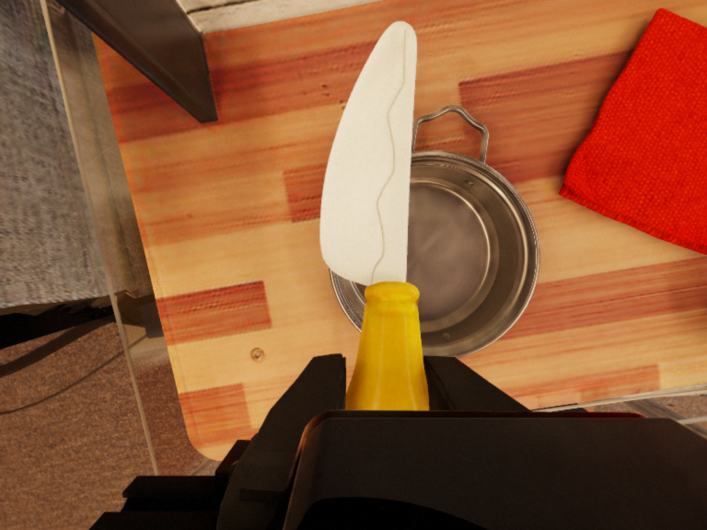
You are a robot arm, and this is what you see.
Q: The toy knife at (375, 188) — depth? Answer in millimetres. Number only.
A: 79
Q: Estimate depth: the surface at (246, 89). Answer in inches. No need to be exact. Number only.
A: 6
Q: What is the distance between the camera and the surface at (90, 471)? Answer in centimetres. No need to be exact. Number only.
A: 74
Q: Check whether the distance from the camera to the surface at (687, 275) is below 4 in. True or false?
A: False.
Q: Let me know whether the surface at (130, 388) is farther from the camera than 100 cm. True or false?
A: False.
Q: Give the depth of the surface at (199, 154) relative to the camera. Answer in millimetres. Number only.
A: 153
